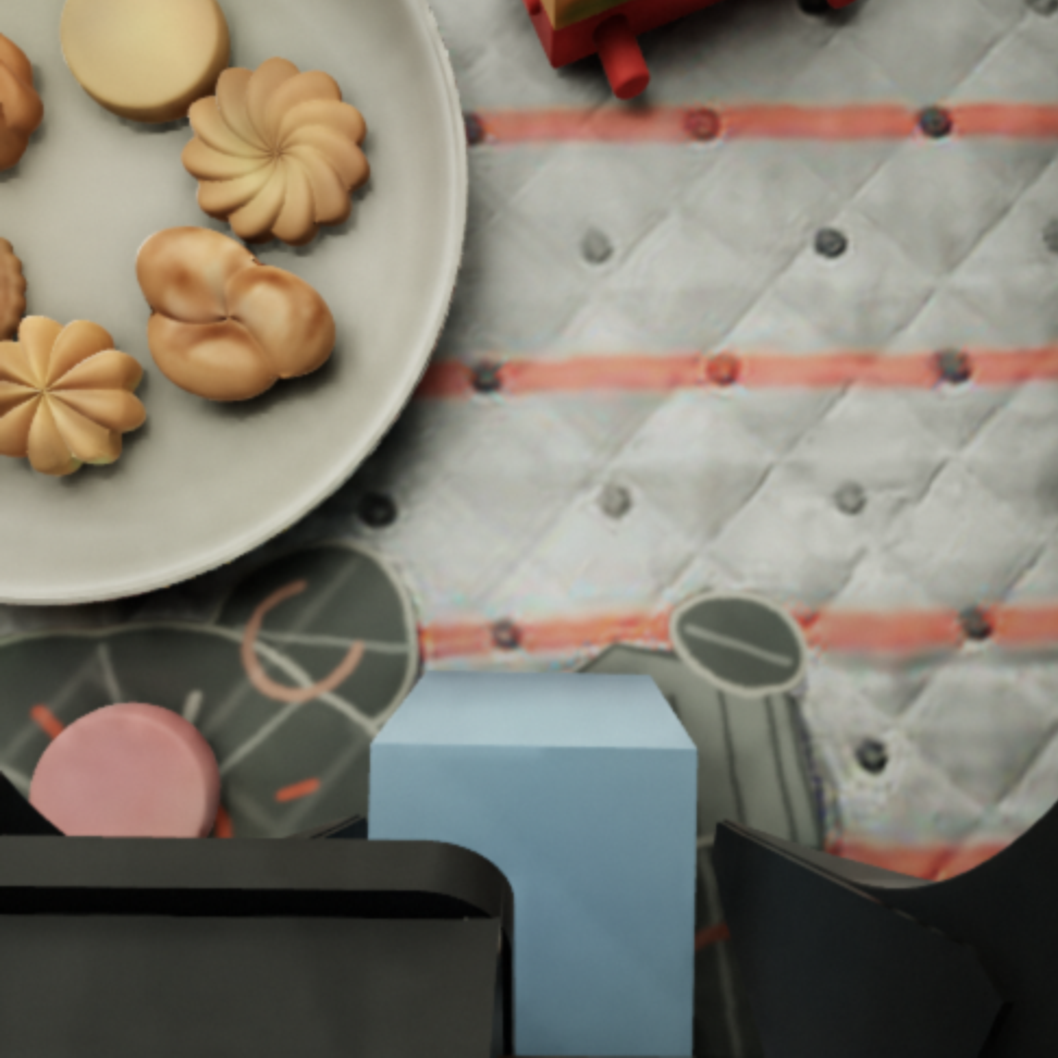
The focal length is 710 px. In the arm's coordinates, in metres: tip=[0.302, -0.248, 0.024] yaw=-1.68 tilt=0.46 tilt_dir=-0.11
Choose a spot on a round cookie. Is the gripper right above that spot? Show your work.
Round cookie: at (144, 42)
Spot straight below the gripper: (543, 773)
Offset right in the picture ≈ -0.105 m
Offset up in the picture ≈ 0.185 m
Picture right, in the arm's axes = (cos(yaw), sin(yaw)) = (cos(-1.68), sin(-1.68)) = (-0.109, -0.994)
Picture up, in the arm's axes = (-sin(yaw), cos(yaw)) = (0.994, -0.109)
Move = offset right × picture right + offset up × picture up = -0.105 × (-0.109, -0.994) + 0.185 × (0.994, -0.109) = (0.195, 0.084) m
New position = tip + move = (0.302, -0.248) + (0.195, 0.084) = (0.497, -0.164) m
Distance to move = √(0.195² + 0.084²) = 0.212 m
Lined up (within 0.02 m)? 0.212 ≥ 0.02, so no
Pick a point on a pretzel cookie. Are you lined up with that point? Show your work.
Pretzel cookie: at (227, 323)
Spot straight below the gripper: (543, 773)
Offset right in the picture ≈ -0.081 m
Offset up in the picture ≈ 0.114 m
Picture right, in the arm's axes = (cos(yaw), sin(yaw)) = (cos(-1.68), sin(-1.68)) = (-0.109, -0.994)
Picture up, in the arm's axes = (-sin(yaw), cos(yaw)) = (0.994, -0.109)
Move = offset right × picture right + offset up × picture up = -0.081 × (-0.109, -0.994) + 0.114 × (0.994, -0.109) = (0.122, 0.068) m
New position = tip + move = (0.302, -0.248) + (0.122, 0.068) = (0.424, -0.180) m
Distance to move = √(0.122² + 0.068²) = 0.140 m
Lined up (within 0.02 m)? 0.140 ≥ 0.02, so no
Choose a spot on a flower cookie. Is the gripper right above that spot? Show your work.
Flower cookie: at (83, 406)
Spot straight below the gripper: (543, 773)
Offset right in the picture ≈ -0.114 m
Offset up in the picture ≈ 0.092 m
Picture right, in the arm's axes = (cos(yaw), sin(yaw)) = (cos(-1.68), sin(-1.68)) = (-0.109, -0.994)
Picture up, in the arm's axes = (-sin(yaw), cos(yaw)) = (0.994, -0.109)
Move = offset right × picture right + offset up × picture up = -0.114 × (-0.109, -0.994) + 0.092 × (0.994, -0.109) = (0.104, 0.103) m
New position = tip + move = (0.302, -0.248) + (0.104, 0.103) = (0.406, -0.145) m
Distance to move = √(0.104² + 0.103²) = 0.146 m
Lined up (within 0.02 m)? 0.146 ≥ 0.02, so no
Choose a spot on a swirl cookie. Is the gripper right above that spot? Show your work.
Swirl cookie: at (262, 179)
Spot straight below the gripper: (543, 773)
Offset right in the picture ≈ -0.074 m
Offset up in the picture ≈ 0.151 m
Picture right, in the arm's axes = (cos(yaw), sin(yaw)) = (cos(-1.68), sin(-1.68)) = (-0.109, -0.994)
Picture up, in the arm's axes = (-sin(yaw), cos(yaw)) = (0.994, -0.109)
Move = offset right × picture right + offset up × picture up = -0.074 × (-0.109, -0.994) + 0.151 × (0.994, -0.109) = (0.158, 0.057) m
New position = tip + move = (0.302, -0.248) + (0.158, 0.057) = (0.460, -0.191) m
Distance to move = √(0.158² + 0.057²) = 0.168 m
Lined up (within 0.02 m)? 0.168 ≥ 0.02, so no
